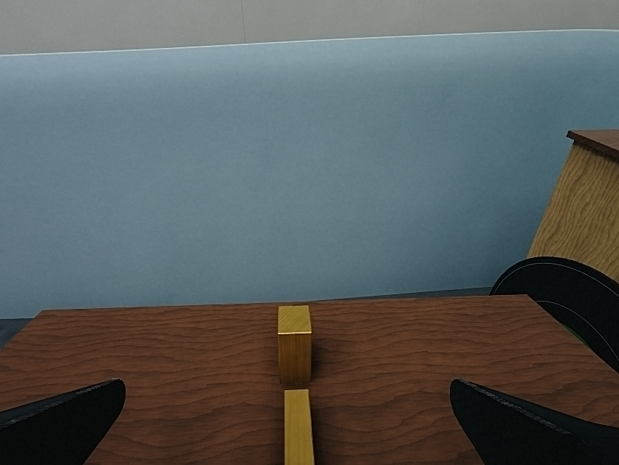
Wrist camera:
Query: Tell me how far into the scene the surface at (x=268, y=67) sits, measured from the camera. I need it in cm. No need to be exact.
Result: 43
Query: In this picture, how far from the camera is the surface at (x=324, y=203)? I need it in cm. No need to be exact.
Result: 49
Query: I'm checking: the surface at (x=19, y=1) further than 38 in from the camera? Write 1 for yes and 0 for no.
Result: 0
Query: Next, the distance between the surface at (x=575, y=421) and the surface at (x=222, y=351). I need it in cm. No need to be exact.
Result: 12
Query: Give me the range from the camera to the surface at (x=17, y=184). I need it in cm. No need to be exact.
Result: 45
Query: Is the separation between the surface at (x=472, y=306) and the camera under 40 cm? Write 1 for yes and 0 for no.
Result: 1
